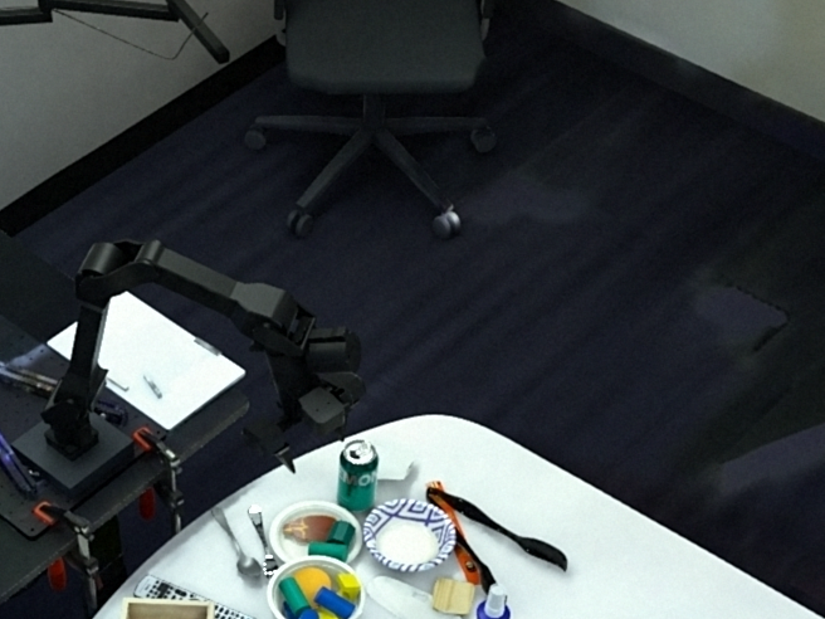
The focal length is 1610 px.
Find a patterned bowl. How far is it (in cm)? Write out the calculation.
Location: (405, 522)
Edges: (363, 535), (454, 535)
Apparent size = 454 - 363 = 91 px
Actual size ≈ 14.8 cm
Distance = focal length * actual size / apparent size = 1610 * 14.8 / 91 = 261.8 cm
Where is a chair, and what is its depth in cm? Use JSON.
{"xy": [332, 38], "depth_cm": 400.0}
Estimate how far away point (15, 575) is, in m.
2.46
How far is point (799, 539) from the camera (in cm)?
360.2
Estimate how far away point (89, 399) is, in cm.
243.2
